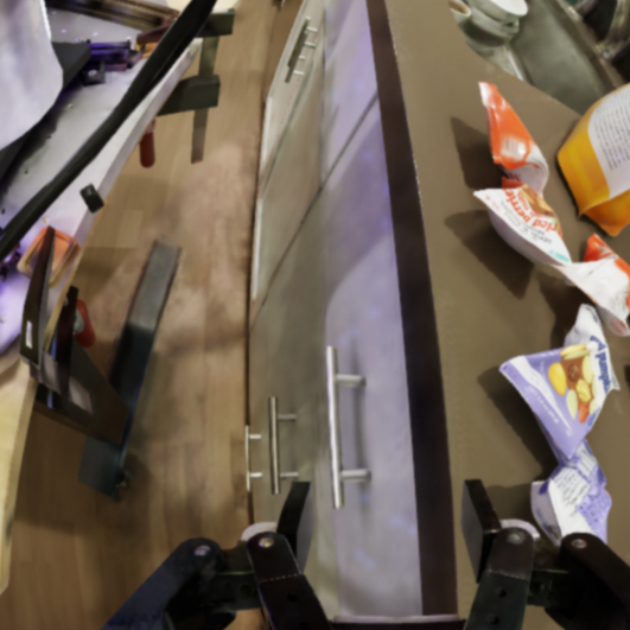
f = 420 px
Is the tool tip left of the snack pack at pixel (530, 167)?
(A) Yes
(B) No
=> (A)
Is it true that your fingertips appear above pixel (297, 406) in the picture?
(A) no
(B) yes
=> (A)
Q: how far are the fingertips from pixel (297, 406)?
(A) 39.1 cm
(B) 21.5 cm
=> (A)
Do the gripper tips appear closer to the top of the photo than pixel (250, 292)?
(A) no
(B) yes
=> (A)
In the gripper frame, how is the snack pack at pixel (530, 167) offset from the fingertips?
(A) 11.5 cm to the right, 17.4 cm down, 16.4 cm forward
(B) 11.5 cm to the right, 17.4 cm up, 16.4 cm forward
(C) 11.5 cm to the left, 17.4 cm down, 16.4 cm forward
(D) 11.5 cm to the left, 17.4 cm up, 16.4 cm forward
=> (B)
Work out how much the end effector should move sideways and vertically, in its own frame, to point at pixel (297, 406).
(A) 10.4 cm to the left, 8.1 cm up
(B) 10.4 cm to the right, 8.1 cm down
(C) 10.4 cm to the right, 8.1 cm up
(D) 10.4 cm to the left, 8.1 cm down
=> (D)
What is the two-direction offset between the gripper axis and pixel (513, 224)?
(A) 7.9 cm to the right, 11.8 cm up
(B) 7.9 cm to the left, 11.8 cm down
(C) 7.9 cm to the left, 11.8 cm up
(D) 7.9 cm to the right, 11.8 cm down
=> (A)
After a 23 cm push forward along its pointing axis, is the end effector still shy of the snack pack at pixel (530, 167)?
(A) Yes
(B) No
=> (B)
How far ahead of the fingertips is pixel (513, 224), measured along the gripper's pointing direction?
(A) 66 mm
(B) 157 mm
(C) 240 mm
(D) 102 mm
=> (D)
